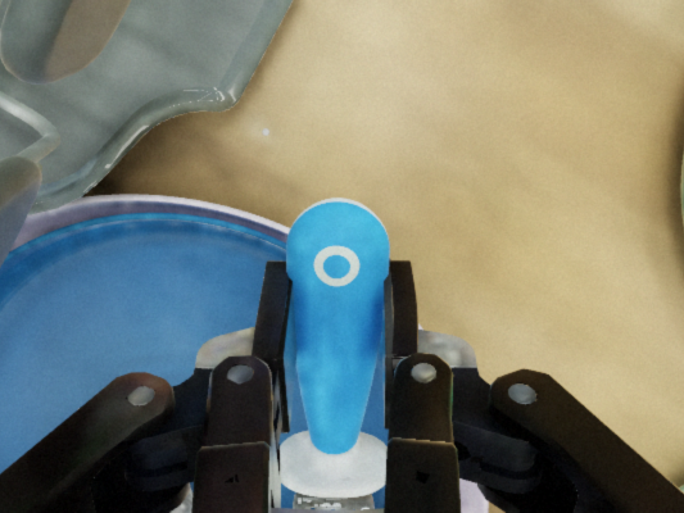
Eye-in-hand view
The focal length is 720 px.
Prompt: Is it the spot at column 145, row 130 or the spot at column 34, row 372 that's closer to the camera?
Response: the spot at column 145, row 130

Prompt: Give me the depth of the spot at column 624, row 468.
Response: 4.7 inches from the camera.

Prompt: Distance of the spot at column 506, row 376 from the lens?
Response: About 5.4 inches from the camera.

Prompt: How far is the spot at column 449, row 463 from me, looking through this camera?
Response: I'd say 4.5 inches.

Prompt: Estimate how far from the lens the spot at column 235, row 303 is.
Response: 10.3 inches.

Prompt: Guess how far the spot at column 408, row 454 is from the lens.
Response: 4.6 inches.

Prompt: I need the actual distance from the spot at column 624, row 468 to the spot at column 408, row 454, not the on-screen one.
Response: Just about 1.4 inches.

